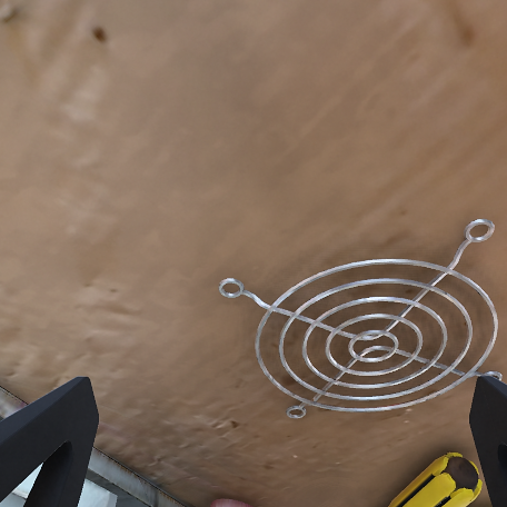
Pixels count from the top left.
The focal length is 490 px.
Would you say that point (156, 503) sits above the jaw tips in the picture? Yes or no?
no
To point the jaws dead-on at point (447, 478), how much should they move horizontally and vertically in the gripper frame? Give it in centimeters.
right by 7.1 centimetres / down by 9.0 centimetres
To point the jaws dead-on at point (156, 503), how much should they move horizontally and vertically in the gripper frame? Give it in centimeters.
left by 5.7 centimetres / down by 13.1 centimetres
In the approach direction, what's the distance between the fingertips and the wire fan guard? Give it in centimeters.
4.2 centimetres
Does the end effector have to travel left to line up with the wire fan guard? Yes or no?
no
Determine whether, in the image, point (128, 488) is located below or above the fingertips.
below
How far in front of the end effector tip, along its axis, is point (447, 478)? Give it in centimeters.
5.3 centimetres
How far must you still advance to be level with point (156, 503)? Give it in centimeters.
6.6 centimetres
